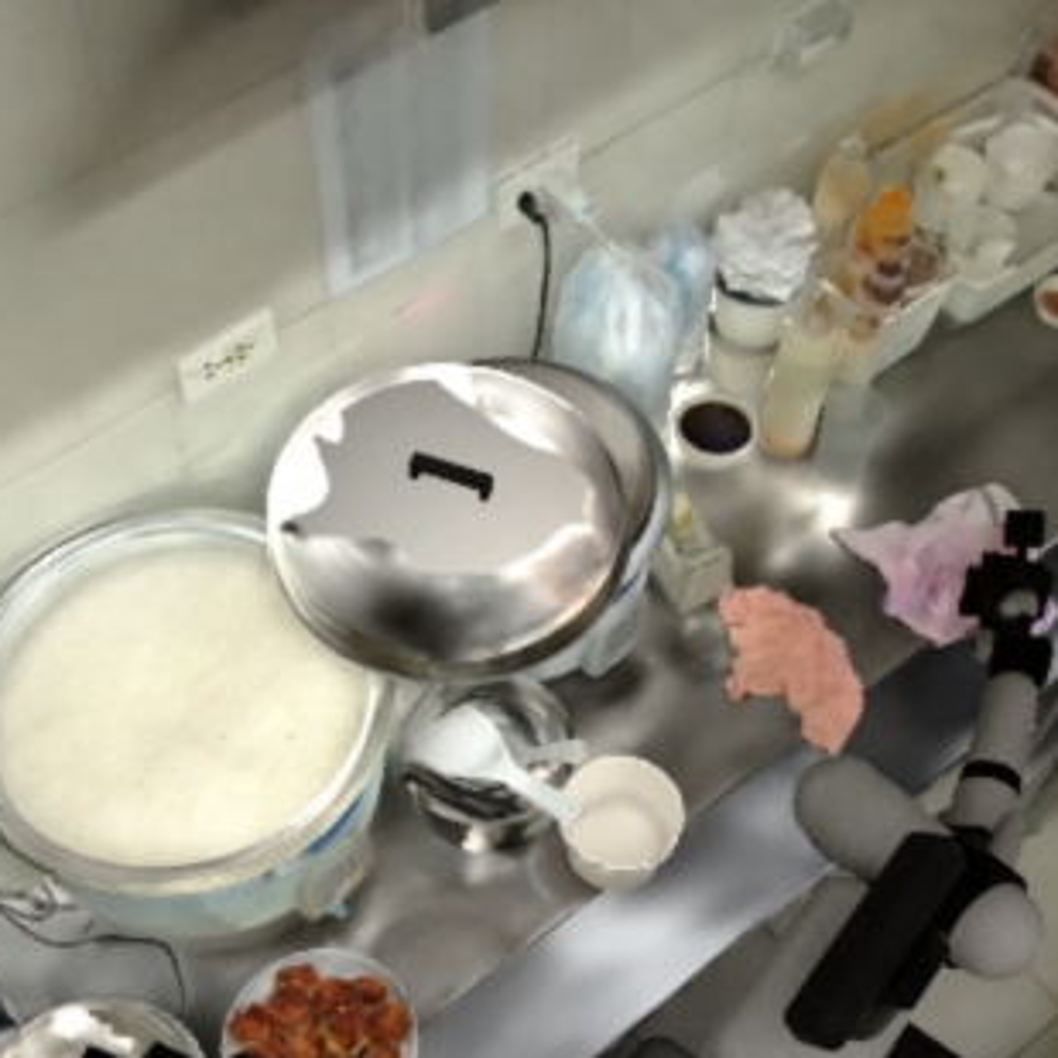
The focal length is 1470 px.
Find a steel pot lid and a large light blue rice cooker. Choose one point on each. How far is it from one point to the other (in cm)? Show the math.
Steel pot lid: at (529, 552), depth ≈ 155.7 cm
Large light blue rice cooker: at (251, 891), depth ≈ 153.0 cm
Offset across the image ≈ 45.8 cm
Depth offset = 155.7 - 153.0 = 2.7 cm
Straight-line distance = sqrt(offset across the image^2 + depth offset^2) = sqrt(45.8^2 + 2.7^2) = 45.9 cm
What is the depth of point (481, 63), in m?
1.506
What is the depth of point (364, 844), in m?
1.615
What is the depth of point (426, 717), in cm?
172.3
